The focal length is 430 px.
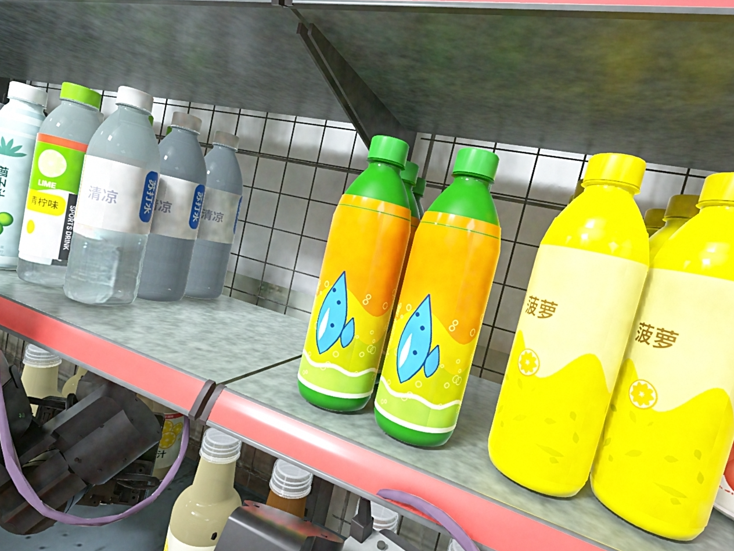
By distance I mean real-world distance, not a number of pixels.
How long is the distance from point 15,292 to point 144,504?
262 mm

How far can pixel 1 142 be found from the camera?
49.6 cm

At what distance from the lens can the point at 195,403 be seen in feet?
1.065

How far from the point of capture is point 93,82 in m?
0.714

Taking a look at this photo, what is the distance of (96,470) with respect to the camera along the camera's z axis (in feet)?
1.224

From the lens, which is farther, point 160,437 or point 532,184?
point 532,184

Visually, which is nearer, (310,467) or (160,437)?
(310,467)

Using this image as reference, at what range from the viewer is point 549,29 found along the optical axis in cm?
25.9

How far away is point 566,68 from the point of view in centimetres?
30.3

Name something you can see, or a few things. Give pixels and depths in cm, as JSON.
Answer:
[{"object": "orange drink bottle", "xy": [409, 400], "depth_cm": 29.8}, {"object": "pineapple drink", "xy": [585, 326], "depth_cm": 26.3}]

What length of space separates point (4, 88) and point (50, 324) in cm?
82.0

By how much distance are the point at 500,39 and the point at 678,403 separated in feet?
0.828

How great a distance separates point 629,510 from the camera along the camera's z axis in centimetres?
26.3

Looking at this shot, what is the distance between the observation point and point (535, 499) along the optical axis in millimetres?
272

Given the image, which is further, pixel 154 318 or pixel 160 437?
pixel 154 318

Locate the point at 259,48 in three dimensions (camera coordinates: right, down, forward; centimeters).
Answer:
(-9.9, -21.0, 39.7)

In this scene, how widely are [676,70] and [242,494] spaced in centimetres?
69.9

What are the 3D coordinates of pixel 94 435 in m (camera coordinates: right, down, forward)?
(-0.238, 0.140, 0.374)
